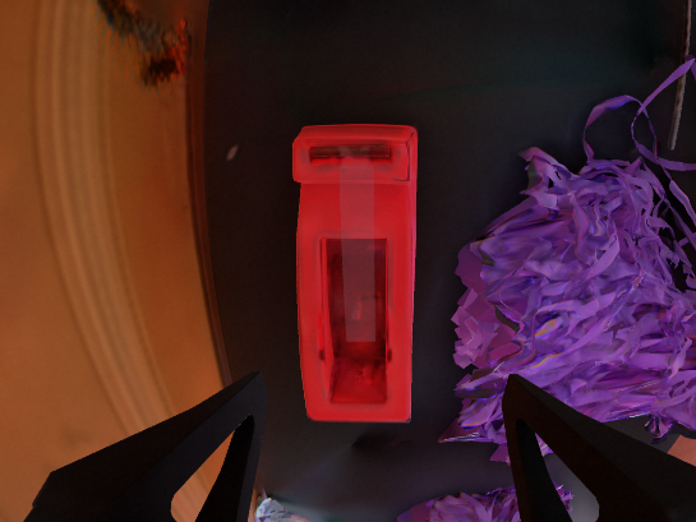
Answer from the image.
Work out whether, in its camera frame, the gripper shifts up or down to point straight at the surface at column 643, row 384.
down
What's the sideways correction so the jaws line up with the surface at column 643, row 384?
7.1 inches to the right
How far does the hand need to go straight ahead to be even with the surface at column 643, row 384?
2.6 inches
